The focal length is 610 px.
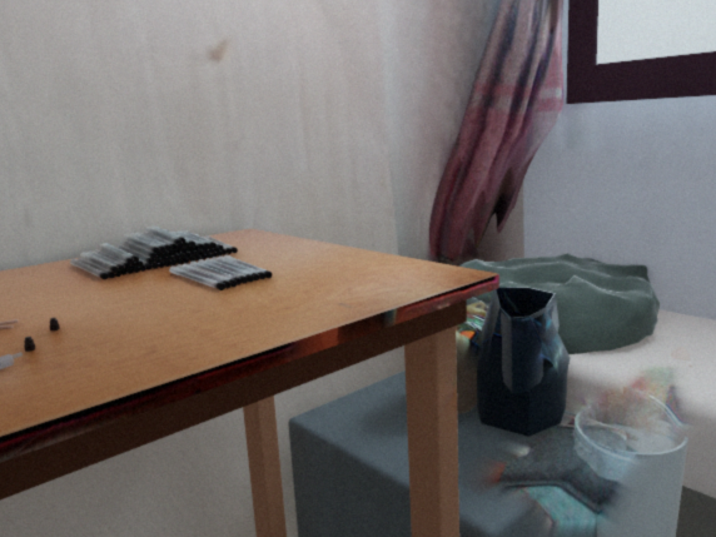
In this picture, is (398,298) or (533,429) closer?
(398,298)

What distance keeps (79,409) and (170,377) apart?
0.072m

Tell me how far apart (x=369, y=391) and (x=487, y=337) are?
339 millimetres

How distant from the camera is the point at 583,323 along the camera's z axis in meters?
1.355

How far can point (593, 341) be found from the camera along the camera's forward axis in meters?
1.340

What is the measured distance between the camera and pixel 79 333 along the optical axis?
0.624 metres

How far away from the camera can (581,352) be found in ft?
4.403

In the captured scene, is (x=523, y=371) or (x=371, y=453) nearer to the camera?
(x=523, y=371)

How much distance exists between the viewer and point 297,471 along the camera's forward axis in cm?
133.2

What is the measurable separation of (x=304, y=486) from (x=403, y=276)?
2.392 ft

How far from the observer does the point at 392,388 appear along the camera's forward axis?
1.438 m

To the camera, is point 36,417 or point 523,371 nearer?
point 36,417

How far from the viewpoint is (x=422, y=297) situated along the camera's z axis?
682 millimetres

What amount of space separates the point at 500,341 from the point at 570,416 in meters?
0.265

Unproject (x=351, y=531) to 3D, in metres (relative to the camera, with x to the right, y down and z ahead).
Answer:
(-0.013, 0.521, 1.212)

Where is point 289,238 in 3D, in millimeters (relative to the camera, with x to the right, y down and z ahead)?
(-121, -53, 1084)

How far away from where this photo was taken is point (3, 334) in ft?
2.079
